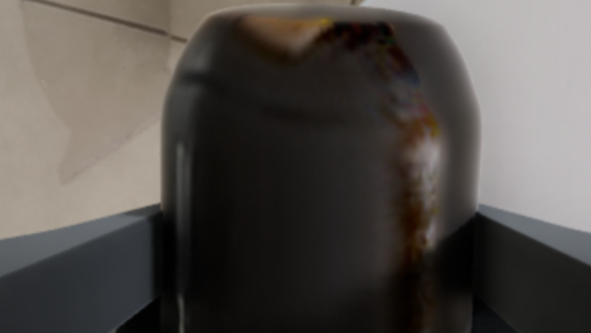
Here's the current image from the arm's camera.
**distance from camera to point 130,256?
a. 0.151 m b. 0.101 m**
b

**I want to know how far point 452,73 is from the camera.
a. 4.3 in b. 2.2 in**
a

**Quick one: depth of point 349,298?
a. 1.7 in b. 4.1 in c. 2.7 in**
b

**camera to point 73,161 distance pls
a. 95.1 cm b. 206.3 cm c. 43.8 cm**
a

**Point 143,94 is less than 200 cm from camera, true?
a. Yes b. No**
a

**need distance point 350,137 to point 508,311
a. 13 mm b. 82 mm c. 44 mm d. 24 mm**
d

